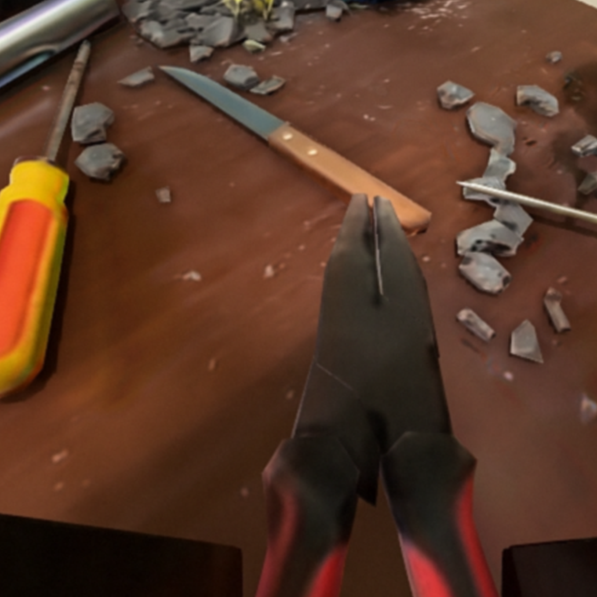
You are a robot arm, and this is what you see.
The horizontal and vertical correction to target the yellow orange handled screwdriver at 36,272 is 144 millimetres left and 64 millimetres up.
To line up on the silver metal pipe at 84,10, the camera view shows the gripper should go up.
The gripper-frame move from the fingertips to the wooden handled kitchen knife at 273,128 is 52 millimetres left, 159 millimetres up and 150 millimetres forward.
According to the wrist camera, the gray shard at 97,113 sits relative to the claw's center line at 170 millimetres up.
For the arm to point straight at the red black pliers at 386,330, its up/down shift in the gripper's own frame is 48 millimetres up.
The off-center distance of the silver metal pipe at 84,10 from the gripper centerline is 206 millimetres left.
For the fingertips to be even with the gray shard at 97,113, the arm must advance 152 millimetres.
